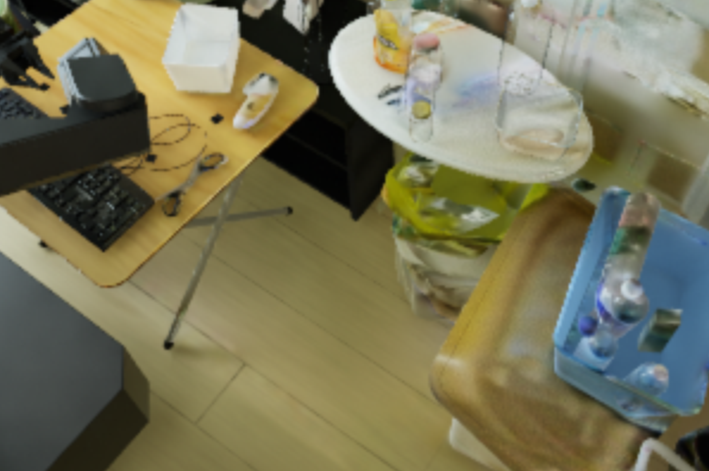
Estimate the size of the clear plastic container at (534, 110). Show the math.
Physical size ≈ 14.6 cm
Edge pixels: (497, 108), (577, 128)
Size in pixels = sqrt((577 - 497)^2 + (128 - 108)^2) = 82 px
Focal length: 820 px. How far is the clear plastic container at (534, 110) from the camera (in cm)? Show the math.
Depth = focal length * physical size / size in pixels = 820 * 14.6 / 82 = 146.0 cm
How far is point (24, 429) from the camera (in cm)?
152.2
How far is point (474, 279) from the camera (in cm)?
172.8
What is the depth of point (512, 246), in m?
1.669
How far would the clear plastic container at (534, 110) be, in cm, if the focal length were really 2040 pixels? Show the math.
Depth = focal length * physical size / size in pixels = 2040 * 14.6 / 82 = 363.2 cm
